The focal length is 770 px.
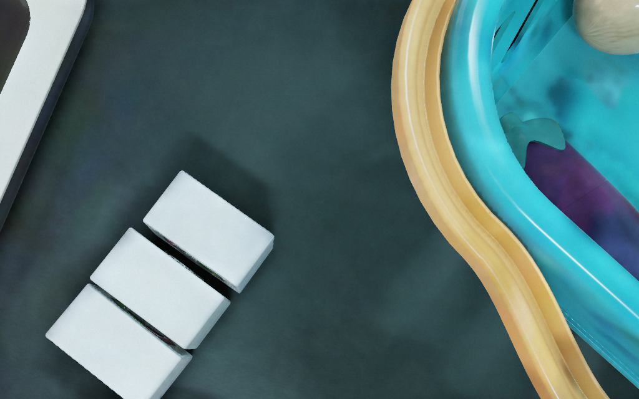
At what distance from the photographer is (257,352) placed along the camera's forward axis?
10.63 inches

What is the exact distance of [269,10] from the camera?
0.941 feet

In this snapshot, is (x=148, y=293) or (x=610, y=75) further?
(x=610, y=75)

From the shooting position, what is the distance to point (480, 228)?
15.8 centimetres

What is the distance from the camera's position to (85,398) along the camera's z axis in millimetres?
261

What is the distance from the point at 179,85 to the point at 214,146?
2.6 cm

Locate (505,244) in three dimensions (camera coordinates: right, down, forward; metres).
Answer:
(0.038, 0.009, 0.157)

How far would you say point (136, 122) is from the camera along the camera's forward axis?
0.903ft

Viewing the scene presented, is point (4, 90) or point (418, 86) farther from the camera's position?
point (4, 90)

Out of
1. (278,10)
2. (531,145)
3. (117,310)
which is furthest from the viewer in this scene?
(278,10)

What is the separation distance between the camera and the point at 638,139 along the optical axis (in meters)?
0.293

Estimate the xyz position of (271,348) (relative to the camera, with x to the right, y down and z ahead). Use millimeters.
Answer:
(-17, 53, 271)

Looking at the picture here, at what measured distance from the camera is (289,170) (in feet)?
0.918

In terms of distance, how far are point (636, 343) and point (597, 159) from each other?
0.146 meters

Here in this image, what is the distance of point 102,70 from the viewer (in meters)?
0.276

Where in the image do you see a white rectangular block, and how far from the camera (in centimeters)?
(123, 268), 23.6 centimeters

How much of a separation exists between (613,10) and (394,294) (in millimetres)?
125

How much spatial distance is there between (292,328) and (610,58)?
160 mm
